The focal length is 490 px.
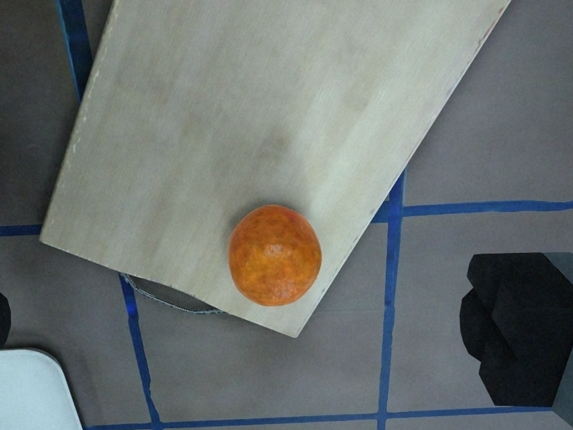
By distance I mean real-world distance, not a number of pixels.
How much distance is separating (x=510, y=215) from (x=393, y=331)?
0.498ft

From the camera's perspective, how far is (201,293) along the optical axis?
42.9cm

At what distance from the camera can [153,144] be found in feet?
1.212

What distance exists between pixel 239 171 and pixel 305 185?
5.3cm

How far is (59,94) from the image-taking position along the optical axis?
36.8 centimetres

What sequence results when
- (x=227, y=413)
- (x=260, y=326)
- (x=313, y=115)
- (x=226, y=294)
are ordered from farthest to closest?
(x=227, y=413) > (x=260, y=326) > (x=226, y=294) > (x=313, y=115)

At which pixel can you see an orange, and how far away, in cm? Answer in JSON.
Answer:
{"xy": [273, 245], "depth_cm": 33.8}

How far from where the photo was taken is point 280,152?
376 mm

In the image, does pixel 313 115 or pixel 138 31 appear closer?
pixel 138 31

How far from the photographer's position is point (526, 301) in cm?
6.5

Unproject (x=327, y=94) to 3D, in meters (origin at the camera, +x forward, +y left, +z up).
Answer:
(0.357, -0.030, 0.088)

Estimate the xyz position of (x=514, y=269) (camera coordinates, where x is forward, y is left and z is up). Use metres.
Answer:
(0.072, -0.034, -0.008)

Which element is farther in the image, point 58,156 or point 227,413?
point 227,413

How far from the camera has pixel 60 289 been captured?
1.453 feet

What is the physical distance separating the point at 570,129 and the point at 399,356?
0.256 m

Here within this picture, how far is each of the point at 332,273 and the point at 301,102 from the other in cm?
15.0

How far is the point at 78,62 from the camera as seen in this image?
1.174ft

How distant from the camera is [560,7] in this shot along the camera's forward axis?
1.157ft
